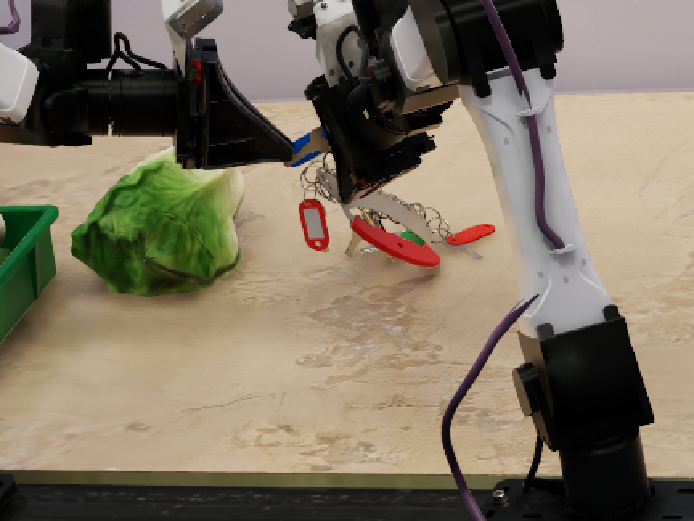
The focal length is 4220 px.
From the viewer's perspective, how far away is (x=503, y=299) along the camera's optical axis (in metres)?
3.558

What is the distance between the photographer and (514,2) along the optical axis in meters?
3.071

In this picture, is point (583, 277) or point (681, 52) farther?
point (681, 52)

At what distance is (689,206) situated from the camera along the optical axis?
11.986 feet

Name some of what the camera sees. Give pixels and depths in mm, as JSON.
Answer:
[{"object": "grey keyring", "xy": [402, 213], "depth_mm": 3656}]

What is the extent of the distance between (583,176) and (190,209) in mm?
354

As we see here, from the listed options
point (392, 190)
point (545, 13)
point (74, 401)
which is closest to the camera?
point (545, 13)

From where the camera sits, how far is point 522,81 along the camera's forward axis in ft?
10.041

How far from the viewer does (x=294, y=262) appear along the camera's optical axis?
3702 mm

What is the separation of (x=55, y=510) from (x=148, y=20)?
0.817 meters

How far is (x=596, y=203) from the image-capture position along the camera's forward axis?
145.46 inches

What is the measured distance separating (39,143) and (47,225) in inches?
10.00

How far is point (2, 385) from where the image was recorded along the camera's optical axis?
3.593 meters

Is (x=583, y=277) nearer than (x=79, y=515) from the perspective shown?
Yes

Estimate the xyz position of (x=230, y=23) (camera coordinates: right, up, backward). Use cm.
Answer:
(-11.1, 22.6, -402.3)

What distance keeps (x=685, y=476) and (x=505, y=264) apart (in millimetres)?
443

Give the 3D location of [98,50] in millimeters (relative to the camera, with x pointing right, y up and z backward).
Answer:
(-208, 175, -3526)

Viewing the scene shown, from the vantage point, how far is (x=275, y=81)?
403.6 cm
